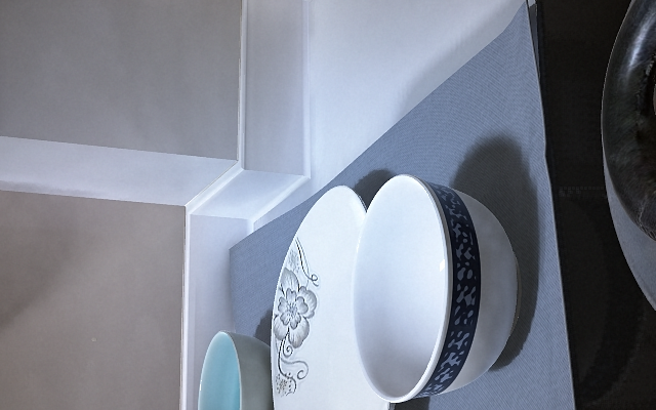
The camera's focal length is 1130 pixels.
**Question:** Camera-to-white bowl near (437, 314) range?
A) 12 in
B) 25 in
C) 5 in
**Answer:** B) 25 in

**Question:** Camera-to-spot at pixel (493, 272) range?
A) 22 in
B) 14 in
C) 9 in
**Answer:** A) 22 in

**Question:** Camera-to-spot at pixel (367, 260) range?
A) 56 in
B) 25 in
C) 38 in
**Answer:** B) 25 in

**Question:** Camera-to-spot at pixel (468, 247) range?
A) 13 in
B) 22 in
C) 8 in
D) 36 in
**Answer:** B) 22 in

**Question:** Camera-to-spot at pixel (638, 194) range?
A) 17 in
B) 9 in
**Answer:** A) 17 in

